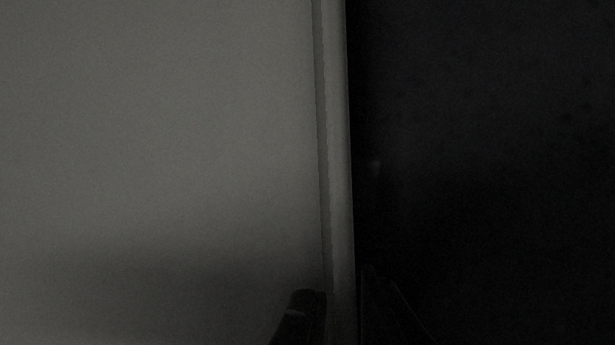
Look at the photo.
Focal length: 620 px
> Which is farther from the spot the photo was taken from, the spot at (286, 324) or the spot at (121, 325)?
Farther: the spot at (121, 325)
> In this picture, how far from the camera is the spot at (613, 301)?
0.123 m, roughly.
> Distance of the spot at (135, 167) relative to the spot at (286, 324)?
~0.046 m
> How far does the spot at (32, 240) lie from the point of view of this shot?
It's about 0.130 m away.
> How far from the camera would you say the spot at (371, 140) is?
I'd estimate 0.121 m.
